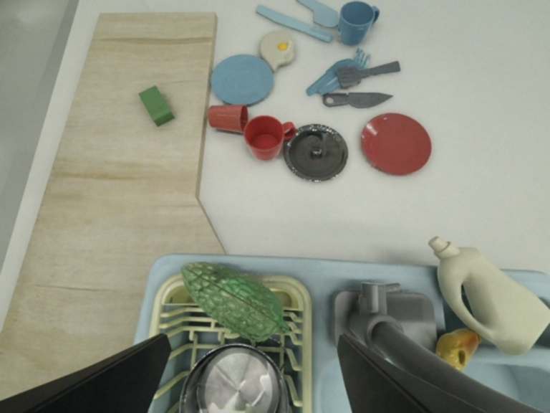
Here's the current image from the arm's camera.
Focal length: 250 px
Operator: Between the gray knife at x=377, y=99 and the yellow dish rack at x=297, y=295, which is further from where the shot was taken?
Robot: gray knife
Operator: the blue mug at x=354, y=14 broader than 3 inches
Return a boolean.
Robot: false
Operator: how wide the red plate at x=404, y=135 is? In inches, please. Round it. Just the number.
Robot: 4
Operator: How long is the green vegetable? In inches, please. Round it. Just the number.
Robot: 4
